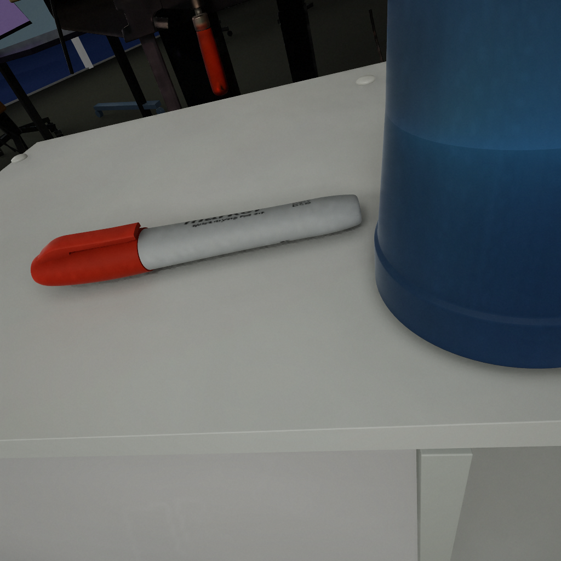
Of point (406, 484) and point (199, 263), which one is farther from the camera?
point (199, 263)
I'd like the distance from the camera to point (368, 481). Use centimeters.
about 12.4 centimetres
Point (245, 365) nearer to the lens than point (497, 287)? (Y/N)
N
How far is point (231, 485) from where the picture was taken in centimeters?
about 13.6 centimetres
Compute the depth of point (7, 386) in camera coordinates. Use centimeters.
about 13.4 centimetres
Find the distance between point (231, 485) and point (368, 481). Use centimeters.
about 4.7 centimetres
